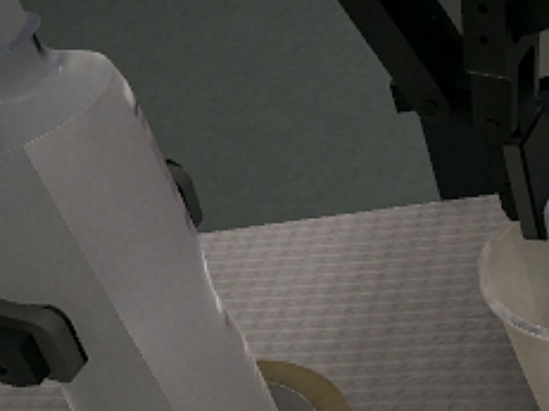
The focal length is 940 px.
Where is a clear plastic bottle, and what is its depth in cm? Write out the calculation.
Position in the image: (89, 157)
Edge pixels: (12, 301), (178, 191)
Apparent span = √((178 - 12)² + (301 - 191)²) = 199 px
Real span ≈ 4.8 cm
Depth = focal length × real span / apparent span = 940 × 4.8 / 199 = 22.7 cm
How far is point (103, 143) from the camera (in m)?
0.219
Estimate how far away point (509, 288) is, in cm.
32.7
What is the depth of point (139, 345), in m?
0.244
